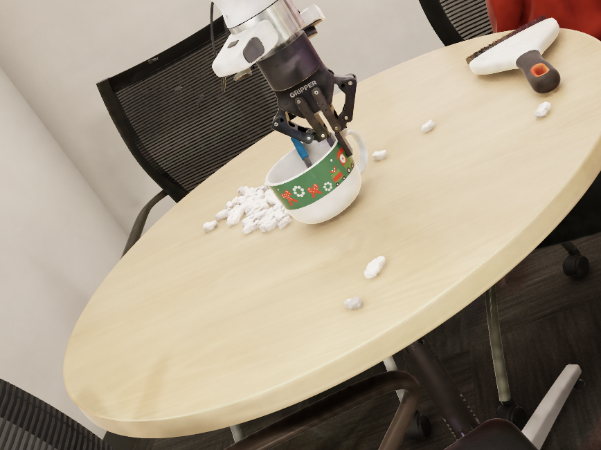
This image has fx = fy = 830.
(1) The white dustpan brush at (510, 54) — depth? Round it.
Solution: 1.21 meters
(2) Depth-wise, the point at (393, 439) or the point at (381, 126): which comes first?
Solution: the point at (393, 439)
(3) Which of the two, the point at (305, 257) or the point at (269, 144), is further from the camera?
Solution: the point at (269, 144)
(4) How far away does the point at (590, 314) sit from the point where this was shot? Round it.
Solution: 1.87 meters
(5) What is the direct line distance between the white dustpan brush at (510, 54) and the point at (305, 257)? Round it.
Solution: 0.43 meters
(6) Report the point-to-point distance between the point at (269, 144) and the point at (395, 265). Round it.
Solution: 0.74 meters
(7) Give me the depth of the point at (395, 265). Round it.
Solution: 0.94 meters
